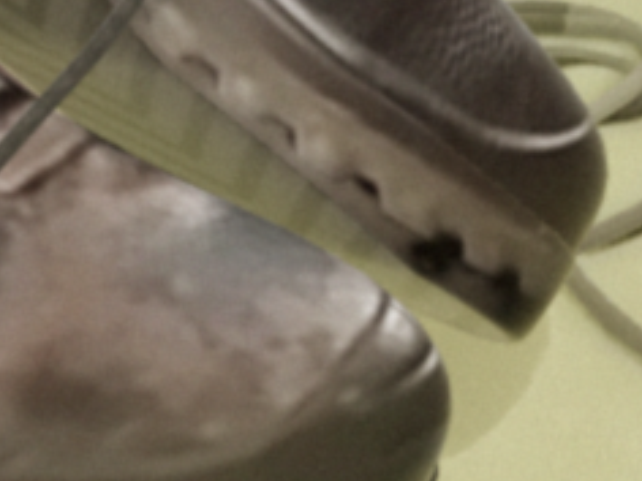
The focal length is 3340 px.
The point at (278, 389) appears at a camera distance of 0.62 metres.
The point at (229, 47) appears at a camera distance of 0.65 metres.
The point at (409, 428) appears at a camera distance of 0.63 metres.
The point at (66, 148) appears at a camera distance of 0.64 metres.
